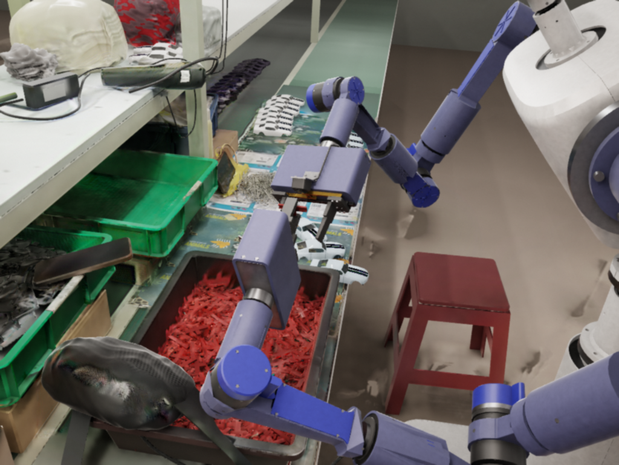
Relative to the camera, the dark rounded blob seen at column 93, row 375 sits at a depth of 76.0cm.
The green crate seen at column 13, row 385 has a depth from the camera of 80.3cm.
Between the red stool seen at column 465, row 287 and the spot at column 387, row 458, the object deeper in the scene is the red stool seen at column 465, row 287.
The distance separating the dark phone seen at column 69, row 266 and the dark rounded blob seen at column 93, row 375 is roughly 27.2cm.
The green crate seen at column 13, row 385 and the red stool seen at column 465, row 287 sit about 132.6cm from each other.
The range from the camera to the dark phone seen at column 69, row 266 is 96.7cm.
Relative to the camera, the spot at column 167, row 238 sits at a depth of 121.9cm.
Looking through the camera, the spot at column 211, row 178 is about 145.5cm away.
